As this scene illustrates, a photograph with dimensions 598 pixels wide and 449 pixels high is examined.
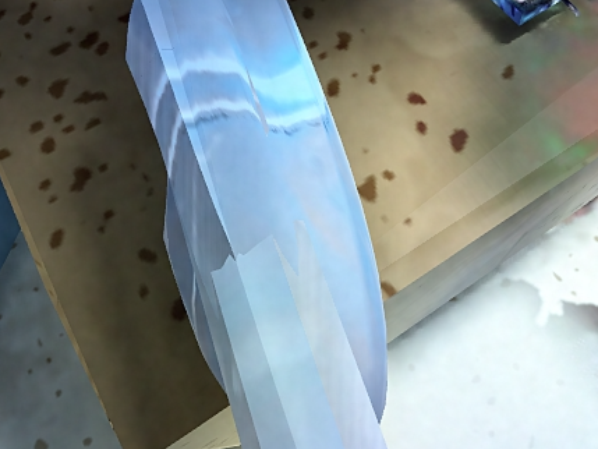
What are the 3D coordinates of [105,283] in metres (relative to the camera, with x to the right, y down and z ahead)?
(-0.041, 0.013, 0.130)

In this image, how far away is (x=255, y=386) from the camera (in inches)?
2.59

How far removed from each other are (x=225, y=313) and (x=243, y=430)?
14 mm

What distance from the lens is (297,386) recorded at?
0.210 feet

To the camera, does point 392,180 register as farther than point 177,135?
Yes

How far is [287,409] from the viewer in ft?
0.20

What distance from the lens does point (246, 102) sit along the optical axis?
8.3cm

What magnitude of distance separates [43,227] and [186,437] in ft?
0.19

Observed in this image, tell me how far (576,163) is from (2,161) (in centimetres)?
13.9

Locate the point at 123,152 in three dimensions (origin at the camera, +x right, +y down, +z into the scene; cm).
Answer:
(-4.1, -1.8, 14.3)

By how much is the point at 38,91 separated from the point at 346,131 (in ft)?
0.26

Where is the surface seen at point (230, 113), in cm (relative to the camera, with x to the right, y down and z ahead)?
(-0.9, -1.6, 8.1)

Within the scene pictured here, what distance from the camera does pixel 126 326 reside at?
0.13 m

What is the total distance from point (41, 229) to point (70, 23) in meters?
0.06

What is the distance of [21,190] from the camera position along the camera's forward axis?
5.63 inches

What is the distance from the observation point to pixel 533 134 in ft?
0.41

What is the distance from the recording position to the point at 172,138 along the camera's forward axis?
0.08m

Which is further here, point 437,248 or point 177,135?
point 437,248

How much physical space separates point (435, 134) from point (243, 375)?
3.32 inches

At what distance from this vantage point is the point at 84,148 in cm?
14.5
